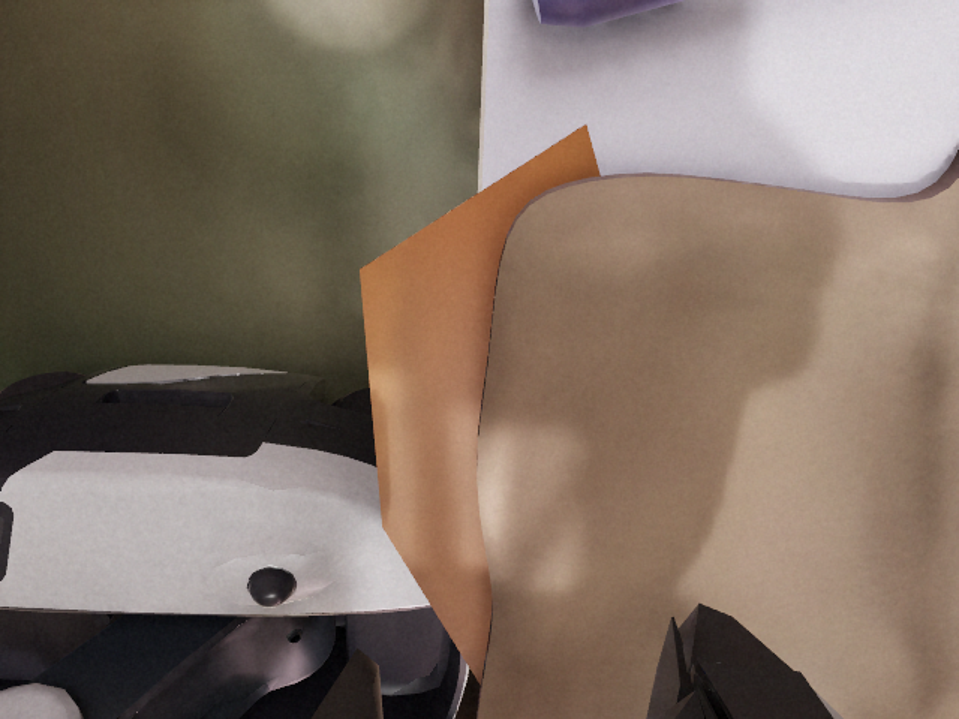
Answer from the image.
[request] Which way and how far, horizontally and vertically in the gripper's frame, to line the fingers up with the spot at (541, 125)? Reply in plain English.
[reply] To line the gripper up with the spot at (541, 125) in its own frame, it should move 0.5 cm to the right and 8.3 cm up.
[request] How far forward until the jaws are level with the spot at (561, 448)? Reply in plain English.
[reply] The axial distance from the jaws to the spot at (561, 448) is 2.0 cm.
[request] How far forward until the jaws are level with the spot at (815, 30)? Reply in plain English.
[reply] The axial distance from the jaws to the spot at (815, 30) is 2.4 cm.
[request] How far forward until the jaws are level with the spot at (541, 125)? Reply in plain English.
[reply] The axial distance from the jaws to the spot at (541, 125) is 2.4 cm.
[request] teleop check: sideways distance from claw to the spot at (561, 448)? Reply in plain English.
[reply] The sideways correction needed to align the end effector with the spot at (561, 448) is 1.0 cm to the right.
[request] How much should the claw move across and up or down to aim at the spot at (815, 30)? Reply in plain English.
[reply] Pointing the fingers straight at the spot at (815, 30) calls for a shift of 4.1 cm to the right and 9.5 cm up.
